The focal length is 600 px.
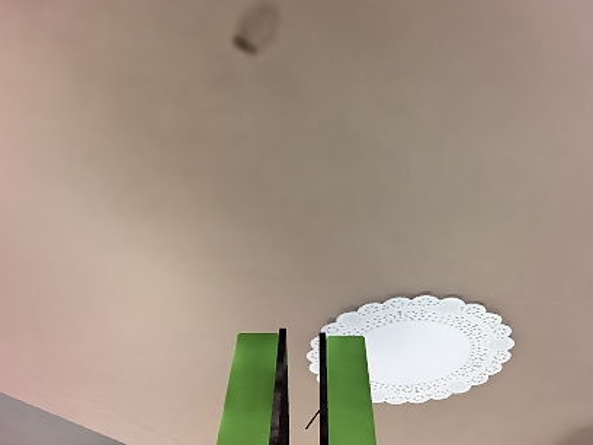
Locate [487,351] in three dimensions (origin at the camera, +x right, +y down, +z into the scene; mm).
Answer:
(91, 61, 284)

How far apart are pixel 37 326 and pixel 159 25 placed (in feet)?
0.548

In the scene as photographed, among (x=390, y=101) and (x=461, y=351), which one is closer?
(x=390, y=101)

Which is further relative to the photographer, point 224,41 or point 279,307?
point 279,307

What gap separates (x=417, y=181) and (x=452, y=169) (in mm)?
12

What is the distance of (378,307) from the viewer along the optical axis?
0.846ft

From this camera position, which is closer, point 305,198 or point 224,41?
point 224,41

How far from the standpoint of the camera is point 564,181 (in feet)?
0.675

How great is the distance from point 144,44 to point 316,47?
48 mm

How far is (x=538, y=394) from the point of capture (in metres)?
0.320

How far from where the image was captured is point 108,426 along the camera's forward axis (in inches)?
13.75

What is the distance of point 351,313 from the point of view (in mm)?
261

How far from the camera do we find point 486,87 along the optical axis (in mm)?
179

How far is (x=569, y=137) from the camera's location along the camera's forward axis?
0.629 feet

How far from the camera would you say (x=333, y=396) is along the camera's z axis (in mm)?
84

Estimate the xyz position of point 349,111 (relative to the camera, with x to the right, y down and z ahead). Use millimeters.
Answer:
(16, -34, 186)

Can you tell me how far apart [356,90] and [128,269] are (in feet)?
0.398

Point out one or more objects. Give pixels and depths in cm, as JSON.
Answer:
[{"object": "white coaster", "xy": [433, 352], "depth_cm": 28.6}]
